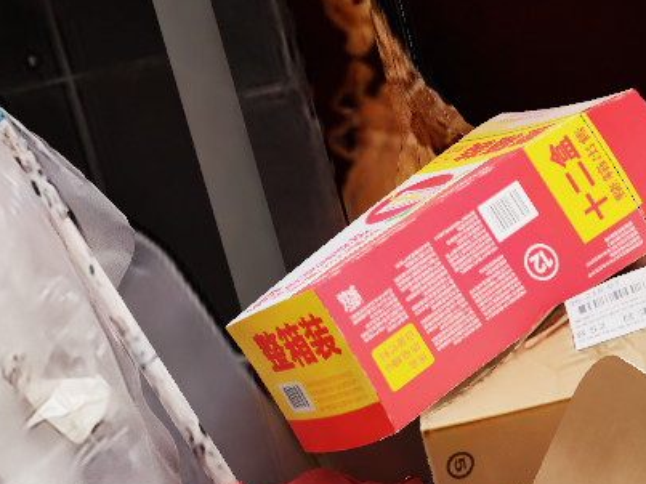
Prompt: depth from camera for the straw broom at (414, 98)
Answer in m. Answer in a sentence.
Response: The distance from the camera to the straw broom at (414, 98) is 2.11 metres.

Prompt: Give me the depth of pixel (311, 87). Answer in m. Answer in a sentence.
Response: The depth of pixel (311, 87) is 2.22 metres.

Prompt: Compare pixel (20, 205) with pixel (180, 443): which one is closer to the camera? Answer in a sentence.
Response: Between pixel (180, 443) and pixel (20, 205), the nearer to the camera turns out to be pixel (20, 205).

